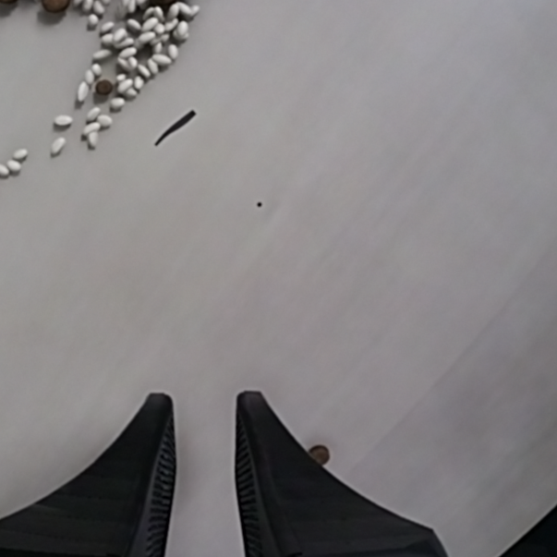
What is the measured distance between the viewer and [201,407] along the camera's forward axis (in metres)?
0.15

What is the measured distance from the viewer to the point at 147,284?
0.14 m

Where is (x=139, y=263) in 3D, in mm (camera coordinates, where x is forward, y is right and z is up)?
(135, -39, 5)

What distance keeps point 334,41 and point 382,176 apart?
40 mm

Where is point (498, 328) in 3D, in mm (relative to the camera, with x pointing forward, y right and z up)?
(159, 76, -14)

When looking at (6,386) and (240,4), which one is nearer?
(240,4)

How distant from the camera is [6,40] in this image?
110 mm

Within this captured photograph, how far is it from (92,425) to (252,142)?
0.10 metres

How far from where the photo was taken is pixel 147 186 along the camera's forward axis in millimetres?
129

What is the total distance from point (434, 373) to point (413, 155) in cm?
7.2

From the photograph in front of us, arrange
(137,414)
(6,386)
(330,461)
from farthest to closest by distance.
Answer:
1. (330,461)
2. (6,386)
3. (137,414)

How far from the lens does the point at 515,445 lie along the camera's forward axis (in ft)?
0.58

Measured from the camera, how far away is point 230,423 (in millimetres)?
155

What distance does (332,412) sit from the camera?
0.523 ft

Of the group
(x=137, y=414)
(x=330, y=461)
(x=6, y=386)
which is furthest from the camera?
(x=330, y=461)

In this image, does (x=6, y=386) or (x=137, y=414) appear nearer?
(x=137, y=414)

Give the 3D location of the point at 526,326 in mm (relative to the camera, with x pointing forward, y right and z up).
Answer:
(160, 88, -13)

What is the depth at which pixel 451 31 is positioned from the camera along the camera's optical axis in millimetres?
127

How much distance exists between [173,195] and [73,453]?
3.71 inches

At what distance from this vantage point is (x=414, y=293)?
15.0 cm

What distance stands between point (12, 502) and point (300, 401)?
117mm

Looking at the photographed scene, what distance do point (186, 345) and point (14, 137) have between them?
0.08 metres
